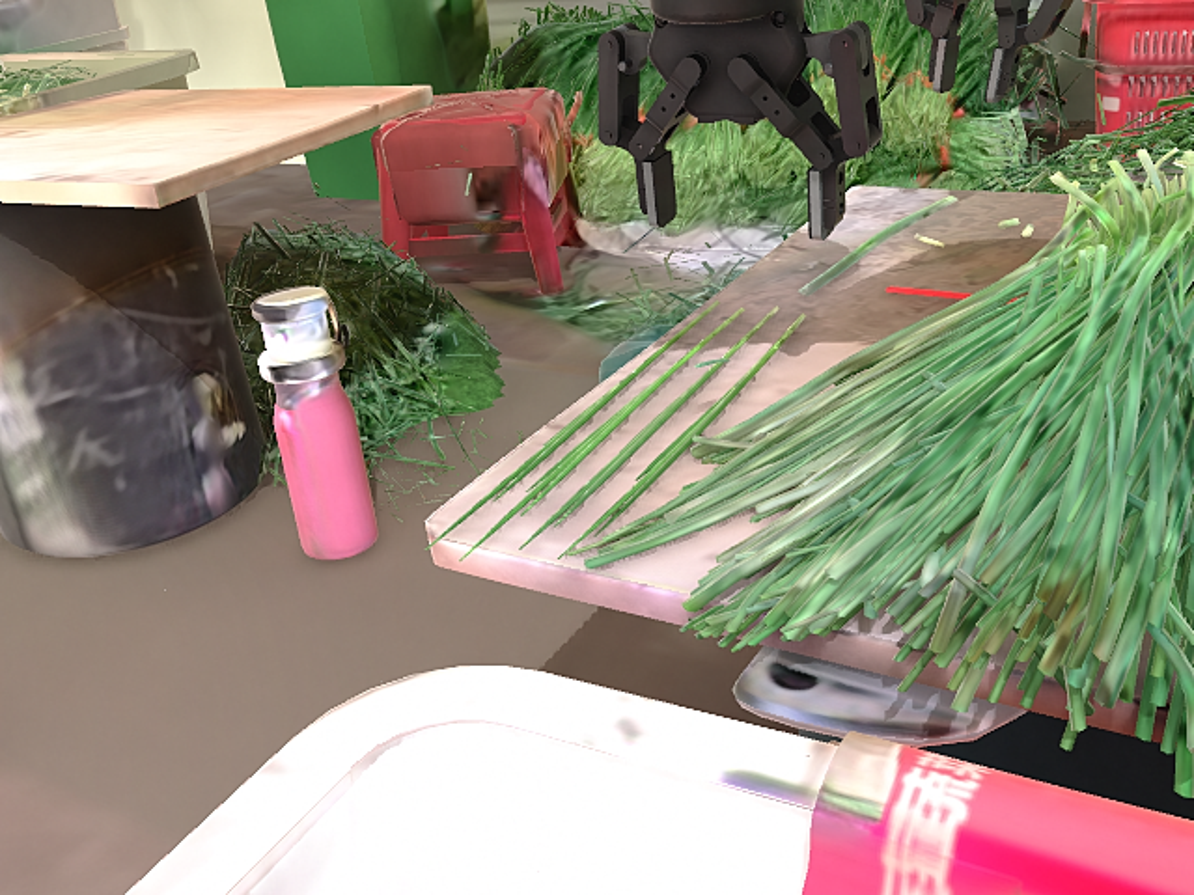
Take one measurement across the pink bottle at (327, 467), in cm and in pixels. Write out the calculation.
Actual span ~ 7.3 cm
Endpoints: (285, 476), (363, 460)
Apparent span = sqrt((363 - 285)**2 + (476 - 460)**2) = 80 px
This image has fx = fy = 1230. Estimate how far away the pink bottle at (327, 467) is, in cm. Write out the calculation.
Depth = focal length * actual span / apparent span = 1230 * 7.3 / 80 = 112.2 cm
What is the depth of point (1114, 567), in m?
0.44
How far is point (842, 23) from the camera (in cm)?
186.4
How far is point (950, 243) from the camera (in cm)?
88.2
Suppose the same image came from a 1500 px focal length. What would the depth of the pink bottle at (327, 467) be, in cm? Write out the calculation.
Depth = focal length * actual span / apparent span = 1500 * 7.3 / 80 = 136.9 cm
